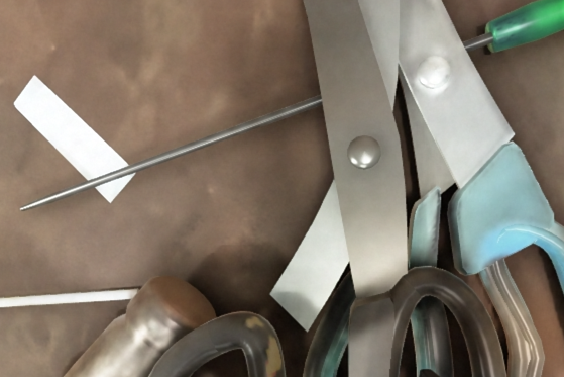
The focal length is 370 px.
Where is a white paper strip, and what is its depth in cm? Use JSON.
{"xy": [94, 160], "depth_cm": 14.8}
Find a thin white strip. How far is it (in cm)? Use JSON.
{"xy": [42, 299], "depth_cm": 14.7}
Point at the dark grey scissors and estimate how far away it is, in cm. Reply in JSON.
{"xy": [362, 103], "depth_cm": 11.3}
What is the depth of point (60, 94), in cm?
15.0
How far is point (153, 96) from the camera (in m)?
0.144
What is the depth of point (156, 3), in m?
0.145
